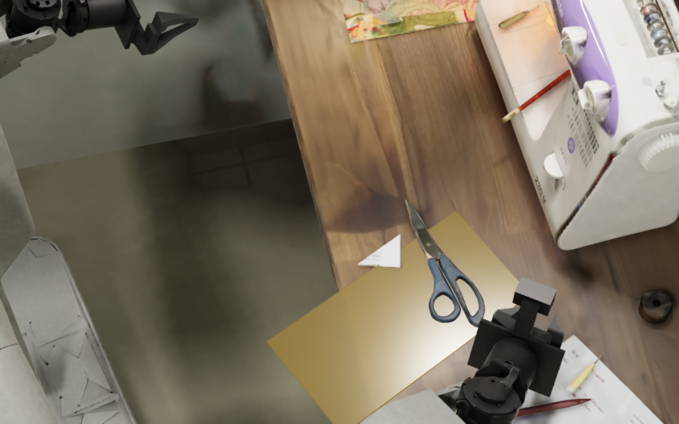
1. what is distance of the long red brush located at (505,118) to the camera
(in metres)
2.16
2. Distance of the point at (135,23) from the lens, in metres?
2.30
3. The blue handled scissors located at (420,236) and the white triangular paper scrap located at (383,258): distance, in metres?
0.06
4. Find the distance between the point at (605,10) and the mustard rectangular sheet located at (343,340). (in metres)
0.50
